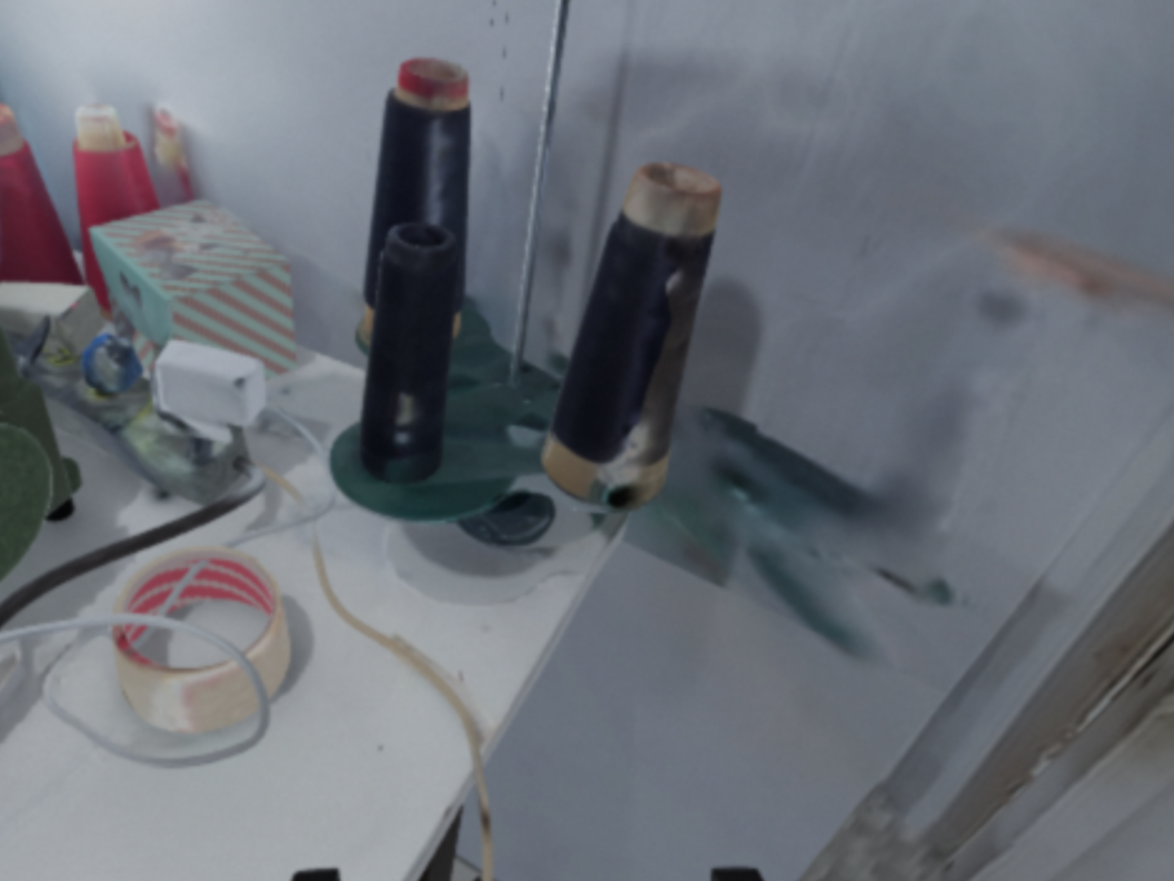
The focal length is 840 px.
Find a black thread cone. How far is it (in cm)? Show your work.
Position in the image: (399, 331)
Edges: (397, 482), (421, 222)
Size in the image = √((421 - 397)² + (482 - 222)²) = 261 px
Real size ≈ 14.0 cm
Depth = focal length · real size / size in the image = 840 · 14.0 / 261 = 45.1 cm
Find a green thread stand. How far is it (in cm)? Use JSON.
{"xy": [486, 456], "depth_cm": 49.2}
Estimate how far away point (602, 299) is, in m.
0.41
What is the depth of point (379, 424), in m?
0.45
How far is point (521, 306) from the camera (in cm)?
50.8
